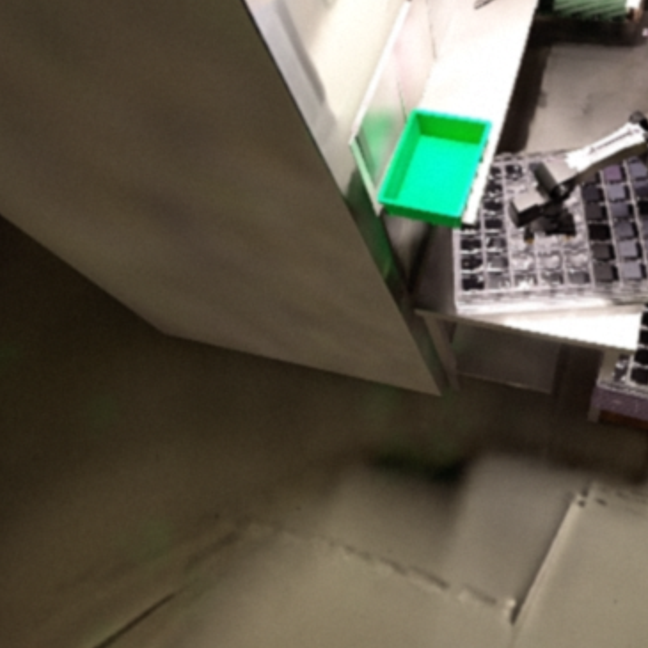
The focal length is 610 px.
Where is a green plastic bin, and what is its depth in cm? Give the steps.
Pixel: (435, 180)
Opposite edges: (417, 219), (451, 115)
Size in the image = √((451 − 417)² + (219 − 115)²) = 109 px
Real size ≈ 23.9 cm
Depth = focal length × real size ÷ size in the image = 610 × 23.9 ÷ 109 = 133.8 cm
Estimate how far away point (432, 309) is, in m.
1.640
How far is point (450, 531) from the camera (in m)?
2.139
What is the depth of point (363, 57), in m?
1.175
